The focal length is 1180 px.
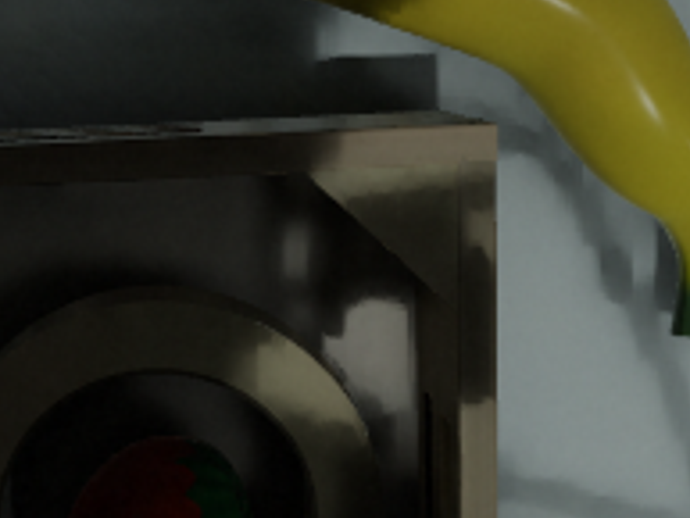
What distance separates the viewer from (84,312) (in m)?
0.275

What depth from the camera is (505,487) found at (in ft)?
1.059

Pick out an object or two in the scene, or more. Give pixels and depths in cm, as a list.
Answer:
- yellow banana (498, 12): 26.3 cm

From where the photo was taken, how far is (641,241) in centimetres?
31.6

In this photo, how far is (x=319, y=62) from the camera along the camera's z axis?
11.64 inches

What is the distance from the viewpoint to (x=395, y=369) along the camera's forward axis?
307 millimetres

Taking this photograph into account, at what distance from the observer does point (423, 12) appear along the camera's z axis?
26.5cm

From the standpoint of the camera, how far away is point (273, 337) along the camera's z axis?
0.926 ft

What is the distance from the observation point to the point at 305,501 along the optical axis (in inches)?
12.12
